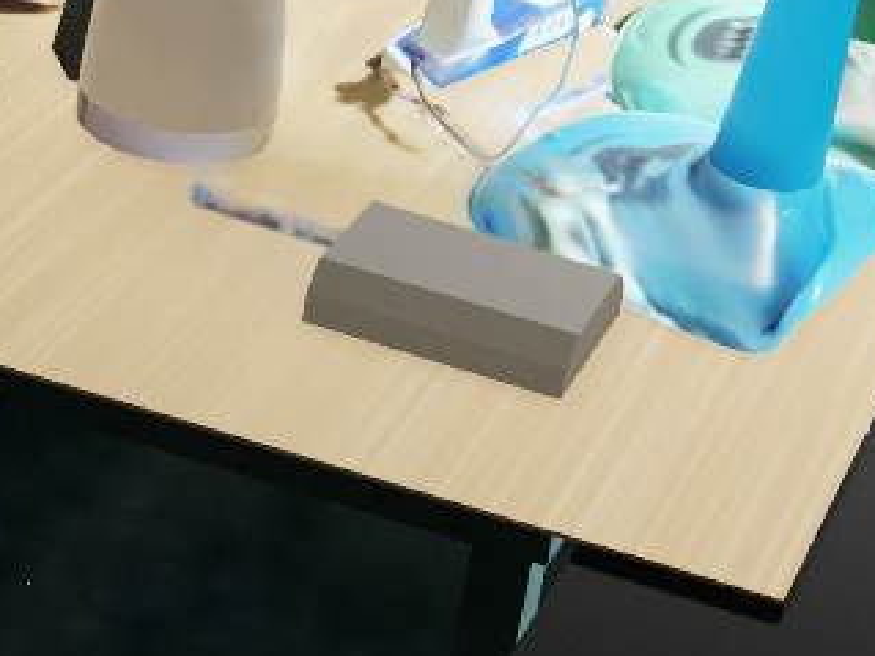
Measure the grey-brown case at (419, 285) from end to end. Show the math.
True span ≈ 21.7 cm
Opposite edges: (321, 256), (601, 340)
Apparent span = sqrt((601 - 321)^2 + (340 - 256)^2) = 292 px
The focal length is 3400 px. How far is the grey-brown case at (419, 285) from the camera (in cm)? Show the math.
Distance = focal length * true span / apparent span = 3400 * 21.7 / 292 = 252.7 cm
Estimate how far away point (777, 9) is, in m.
2.66
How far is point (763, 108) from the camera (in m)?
2.68
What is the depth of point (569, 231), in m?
2.66
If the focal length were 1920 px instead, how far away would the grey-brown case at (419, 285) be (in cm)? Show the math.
Distance = focal length * true span / apparent span = 1920 * 21.7 / 292 = 142.7 cm
